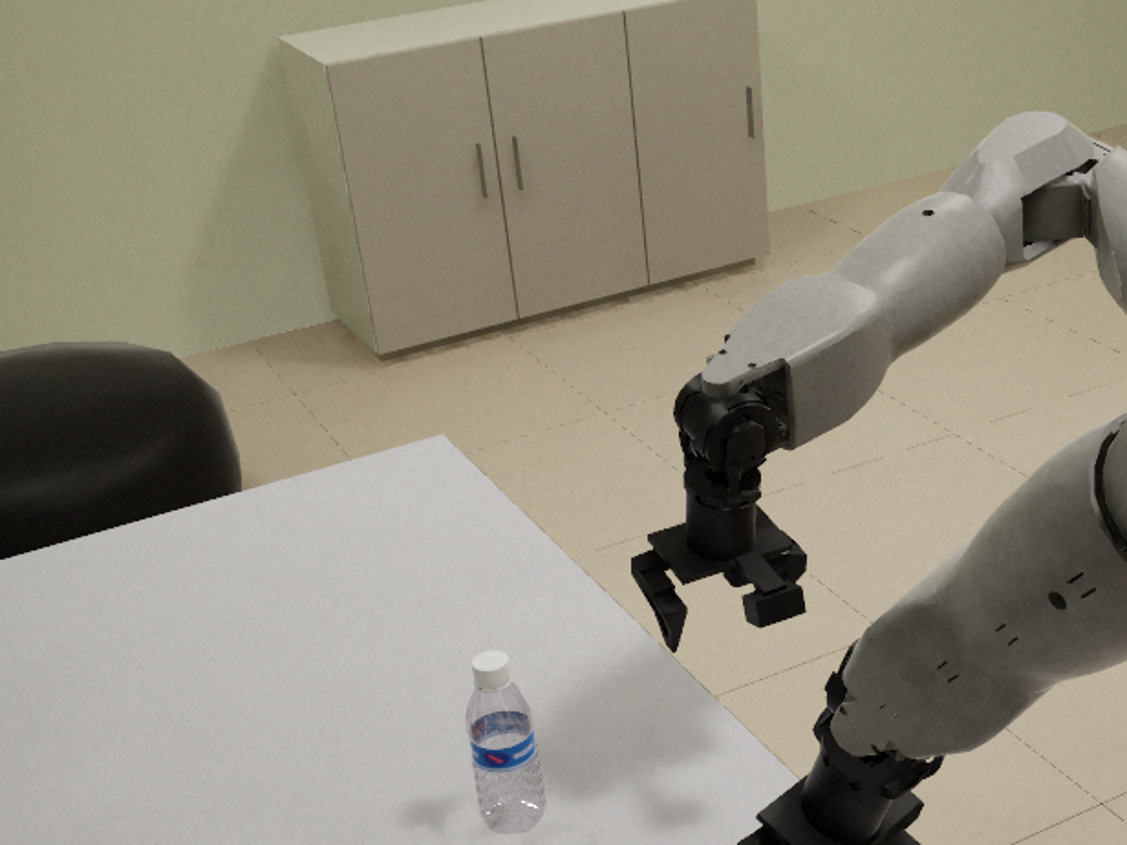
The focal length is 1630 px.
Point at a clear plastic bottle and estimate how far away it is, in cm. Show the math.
Position in the image: (505, 796)
Opposite edges: (472, 765), (539, 754)
Apparent span = √((539 - 472)² + (765 - 754)²) = 68 px
Real span ≈ 5.7 cm
Distance = focal length · real span / apparent span = 1630 · 5.7 / 68 = 136.6 cm
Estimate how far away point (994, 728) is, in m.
0.882
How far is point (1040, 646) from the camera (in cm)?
79.9
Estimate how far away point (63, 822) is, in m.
1.465
